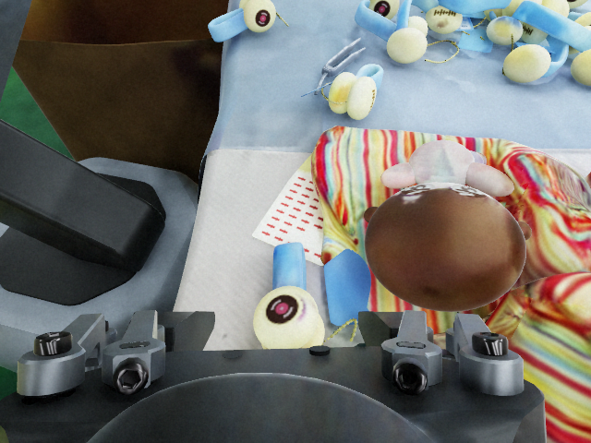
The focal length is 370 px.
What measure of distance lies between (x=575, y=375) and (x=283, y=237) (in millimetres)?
210

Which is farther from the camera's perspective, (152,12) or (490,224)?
(152,12)

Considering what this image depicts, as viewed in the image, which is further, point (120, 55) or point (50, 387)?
point (120, 55)

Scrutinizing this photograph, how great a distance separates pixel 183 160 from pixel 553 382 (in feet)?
3.256

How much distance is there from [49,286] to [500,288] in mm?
769

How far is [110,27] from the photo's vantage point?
113.7 cm

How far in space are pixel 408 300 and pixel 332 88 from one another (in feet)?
0.767

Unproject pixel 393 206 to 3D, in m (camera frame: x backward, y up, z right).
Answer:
(-0.254, 0.010, 0.067)

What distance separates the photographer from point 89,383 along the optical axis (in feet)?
0.229

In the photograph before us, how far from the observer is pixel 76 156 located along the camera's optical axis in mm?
1096

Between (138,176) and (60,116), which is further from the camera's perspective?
(60,116)

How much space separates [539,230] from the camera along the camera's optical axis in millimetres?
267

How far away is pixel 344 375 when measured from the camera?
7.1 cm

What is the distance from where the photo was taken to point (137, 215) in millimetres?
720

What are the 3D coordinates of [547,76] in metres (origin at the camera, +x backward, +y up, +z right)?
(-0.438, 0.172, 0.297)

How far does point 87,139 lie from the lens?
39.95 inches

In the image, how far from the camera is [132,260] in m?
0.698

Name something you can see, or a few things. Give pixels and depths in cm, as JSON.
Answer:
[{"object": "doll", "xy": [479, 258], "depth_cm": 21.5}, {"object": "yellow blue accessory", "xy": [295, 308], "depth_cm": 22.6}]
